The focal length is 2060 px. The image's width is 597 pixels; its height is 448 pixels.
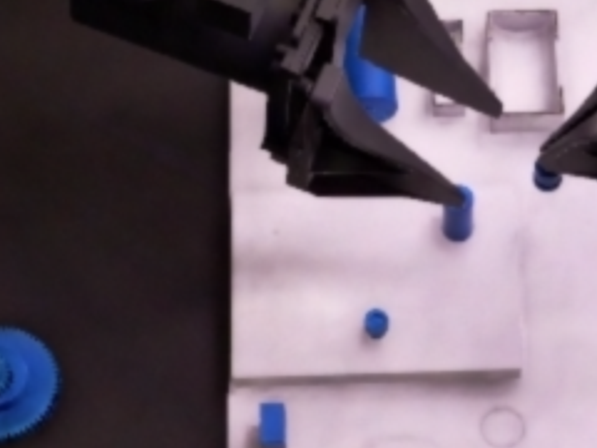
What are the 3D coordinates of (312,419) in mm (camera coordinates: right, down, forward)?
(7, 101, 1063)

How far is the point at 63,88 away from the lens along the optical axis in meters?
1.163

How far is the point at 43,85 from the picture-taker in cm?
116.4

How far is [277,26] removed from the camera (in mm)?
959

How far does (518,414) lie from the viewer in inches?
41.60

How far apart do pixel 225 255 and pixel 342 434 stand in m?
0.123

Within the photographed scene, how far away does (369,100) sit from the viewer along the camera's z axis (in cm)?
110.9

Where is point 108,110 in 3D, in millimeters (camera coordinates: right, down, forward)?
(-105, -62, 1155)

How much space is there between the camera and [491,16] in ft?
3.729

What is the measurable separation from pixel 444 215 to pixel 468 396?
9.5 centimetres

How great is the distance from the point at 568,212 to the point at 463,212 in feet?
0.253

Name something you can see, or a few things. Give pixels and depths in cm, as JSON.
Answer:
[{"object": "large blue gear", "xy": [28, 389], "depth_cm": 107.5}]

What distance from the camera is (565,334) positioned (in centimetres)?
107.4

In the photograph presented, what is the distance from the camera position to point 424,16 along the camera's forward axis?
98.7 cm
